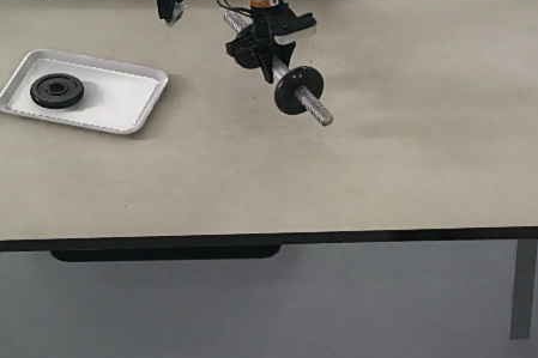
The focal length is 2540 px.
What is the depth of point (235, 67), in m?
4.50
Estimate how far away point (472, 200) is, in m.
4.22
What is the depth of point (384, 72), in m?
4.50
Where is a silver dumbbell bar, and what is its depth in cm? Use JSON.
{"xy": [315, 105], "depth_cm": 426.6}
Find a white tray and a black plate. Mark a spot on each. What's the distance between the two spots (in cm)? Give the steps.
White tray: pixel (121, 96), depth ~ 441.4 cm
Black plate: pixel (283, 93), depth ~ 429.1 cm
Offset in the image plane ~ 28.6 cm
Depth offset = 441.4 - 429.1 = 12.3 cm
Distance = sqrt(offset in the image plane**2 + depth offset**2) = sqrt(28.6**2 + 12.3**2) = 31.1 cm
